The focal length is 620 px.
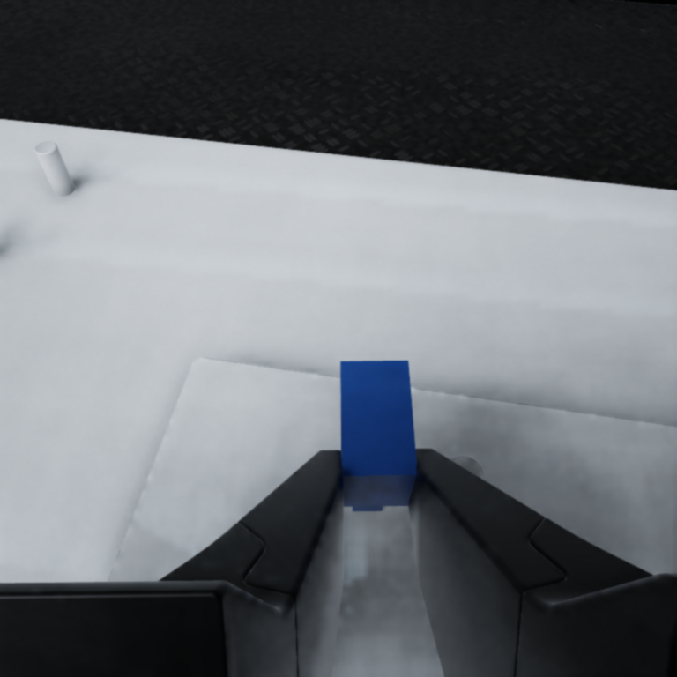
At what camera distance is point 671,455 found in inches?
5.94

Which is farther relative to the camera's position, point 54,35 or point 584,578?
point 54,35

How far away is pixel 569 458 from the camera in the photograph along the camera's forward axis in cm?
15.0

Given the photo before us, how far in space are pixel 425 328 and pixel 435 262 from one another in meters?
0.029

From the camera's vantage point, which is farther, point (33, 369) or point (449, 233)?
point (449, 233)

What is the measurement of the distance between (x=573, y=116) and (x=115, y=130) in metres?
0.199

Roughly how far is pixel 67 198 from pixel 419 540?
194 mm

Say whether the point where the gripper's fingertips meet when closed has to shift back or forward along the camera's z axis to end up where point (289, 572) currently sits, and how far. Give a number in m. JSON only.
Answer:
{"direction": "back", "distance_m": 0.048}

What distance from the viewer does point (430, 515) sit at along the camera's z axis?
0.089m

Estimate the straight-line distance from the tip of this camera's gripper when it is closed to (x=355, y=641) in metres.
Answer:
0.040

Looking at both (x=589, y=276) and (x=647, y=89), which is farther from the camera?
(x=647, y=89)

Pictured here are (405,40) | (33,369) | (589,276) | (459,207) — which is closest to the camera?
(33,369)

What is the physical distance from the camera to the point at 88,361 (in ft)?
0.608

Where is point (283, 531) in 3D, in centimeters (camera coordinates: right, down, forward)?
(-0.6, 2.3, 7.3)

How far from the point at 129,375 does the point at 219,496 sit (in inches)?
2.23

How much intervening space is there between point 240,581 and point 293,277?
0.152 m

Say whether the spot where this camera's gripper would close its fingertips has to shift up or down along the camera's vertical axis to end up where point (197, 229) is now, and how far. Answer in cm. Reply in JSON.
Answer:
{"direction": "up", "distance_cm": 6.4}

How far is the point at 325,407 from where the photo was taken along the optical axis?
0.160 meters

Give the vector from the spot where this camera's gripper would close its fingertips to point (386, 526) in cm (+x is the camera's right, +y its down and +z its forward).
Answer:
(0.6, 1.8, 3.0)

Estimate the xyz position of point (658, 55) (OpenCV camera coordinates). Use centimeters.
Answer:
(15.5, -13.7, 30.0)

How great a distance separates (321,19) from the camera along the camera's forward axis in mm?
323

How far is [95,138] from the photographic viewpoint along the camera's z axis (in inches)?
9.92

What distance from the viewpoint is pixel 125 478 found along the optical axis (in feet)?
0.534

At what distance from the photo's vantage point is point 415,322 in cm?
19.4

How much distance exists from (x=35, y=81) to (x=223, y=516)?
9.76 inches

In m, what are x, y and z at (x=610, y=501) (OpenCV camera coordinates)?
(0.063, 0.038, 0.144)

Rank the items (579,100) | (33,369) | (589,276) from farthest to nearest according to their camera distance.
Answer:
(579,100) > (589,276) > (33,369)
